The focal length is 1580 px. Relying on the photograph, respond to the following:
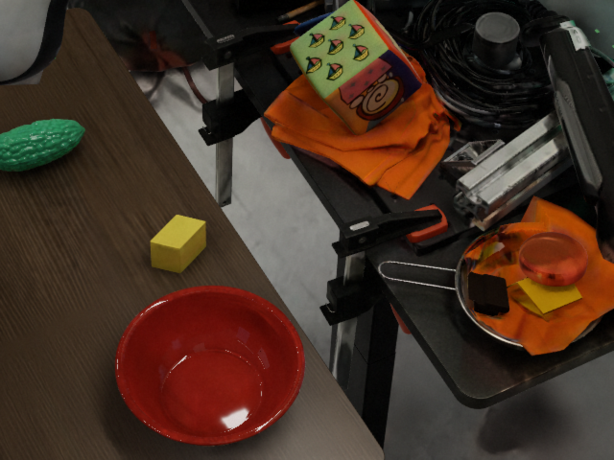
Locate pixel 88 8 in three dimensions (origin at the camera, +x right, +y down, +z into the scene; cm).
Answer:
(-34.5, -35.1, 250.2)

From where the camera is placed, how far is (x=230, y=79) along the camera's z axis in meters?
1.56

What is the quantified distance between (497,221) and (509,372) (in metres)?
0.16

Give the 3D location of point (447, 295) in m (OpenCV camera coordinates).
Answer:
(0.124, 0.058, 1.391)

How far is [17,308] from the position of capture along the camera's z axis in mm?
1418

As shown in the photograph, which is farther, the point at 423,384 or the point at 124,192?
the point at 423,384

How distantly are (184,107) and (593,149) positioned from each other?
1166 mm

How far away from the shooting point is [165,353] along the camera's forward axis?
1.38 metres

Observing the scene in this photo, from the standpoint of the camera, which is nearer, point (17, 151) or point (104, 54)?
point (17, 151)

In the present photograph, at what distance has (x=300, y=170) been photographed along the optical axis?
1.49m

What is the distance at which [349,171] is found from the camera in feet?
4.79

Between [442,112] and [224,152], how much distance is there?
0.27m

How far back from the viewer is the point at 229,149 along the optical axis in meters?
1.65

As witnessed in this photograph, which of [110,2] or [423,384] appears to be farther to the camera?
[110,2]

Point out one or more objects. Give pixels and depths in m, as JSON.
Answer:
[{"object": "red bowl", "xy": [216, 367], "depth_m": 1.379}, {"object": "black clamp", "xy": [352, 288], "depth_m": 1.434}, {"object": "colourful cube", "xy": [378, 81], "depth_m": 1.431}, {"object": "green bumpy oval toy", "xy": [45, 133], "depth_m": 1.496}]

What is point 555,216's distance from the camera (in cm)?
140.5

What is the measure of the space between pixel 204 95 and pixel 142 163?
980 millimetres

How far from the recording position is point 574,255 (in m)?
1.36
